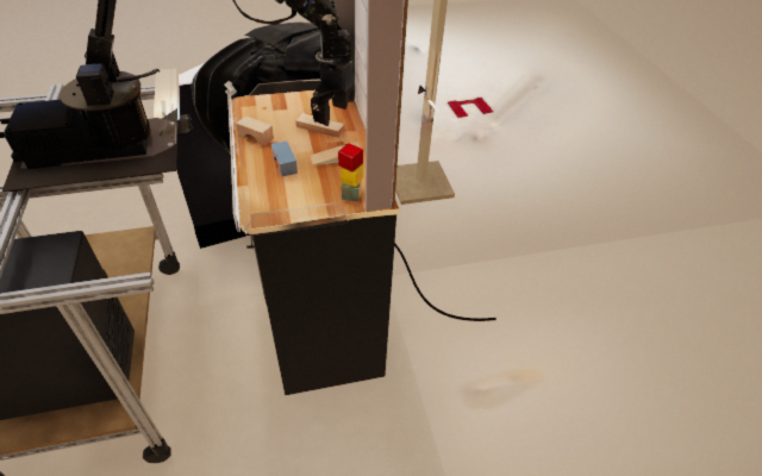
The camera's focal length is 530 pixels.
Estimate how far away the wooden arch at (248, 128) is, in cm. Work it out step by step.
True size ~ 7.2 cm
Opposite edges: (235, 123), (273, 137)
Size in the image = sqrt((273 - 235)**2 + (137 - 123)**2) = 40 px
Depth = focal length * true size / size in the image = 530 * 7.2 / 40 = 95.4 cm
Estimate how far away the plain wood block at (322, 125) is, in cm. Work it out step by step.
True size ~ 9.6 cm
Opposite edges: (296, 119), (342, 131)
Size in the image = sqrt((342 - 296)**2 + (131 - 119)**2) = 48 px
Depth = focal length * true size / size in the image = 530 * 9.6 / 48 = 106.0 cm
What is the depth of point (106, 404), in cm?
100.0
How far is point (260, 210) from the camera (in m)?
0.854
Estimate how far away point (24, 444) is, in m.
0.942
